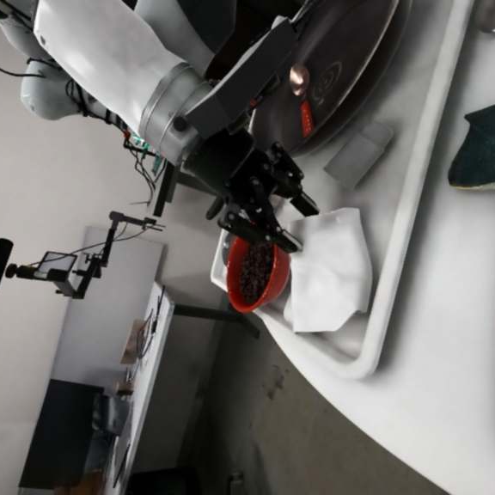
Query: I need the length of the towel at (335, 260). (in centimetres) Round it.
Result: approx. 13cm
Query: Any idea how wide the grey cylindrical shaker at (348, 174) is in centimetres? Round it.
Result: approx. 4cm
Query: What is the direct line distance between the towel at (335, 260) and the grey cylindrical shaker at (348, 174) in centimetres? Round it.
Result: approx. 11cm
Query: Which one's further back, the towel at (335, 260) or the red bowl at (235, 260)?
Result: the red bowl
